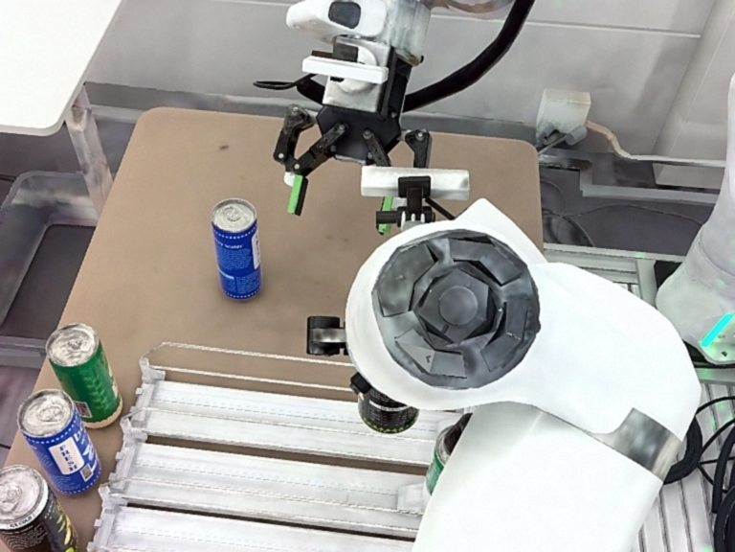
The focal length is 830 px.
Question: Estimate how far from the lens the blue water can @ (62, 459) is. I need it in millimeters.
Answer: I'd say 804 millimetres.

Question: Compute the depth of the point at (511, 291) in camera coordinates. I need it in millimeters.
Answer: 345 millimetres.

Question: Depth reading at the green drink can @ (82, 347) (millimeters)?
Answer: 832 millimetres, roughly.

Question: How much distance lies between the green drink can @ (82, 347) and the blue water can @ (62, 459), point to point (millimeters)?
Answer: My estimate is 110 millimetres.

Question: Could you tell me how far apart the point at (322, 546) and the white can rack @ (180, 468) really are (millimeters)?
Answer: It's about 173 millimetres.

Question: Please estimate how far the point at (122, 222) lies from the point at (516, 155). I need it in millimeters.
Answer: Looks like 567 millimetres.

Question: Looking at this photo, what's the depth of the white can rack @ (180, 468) (millimeters)?
Answer: Looks like 883 millimetres.

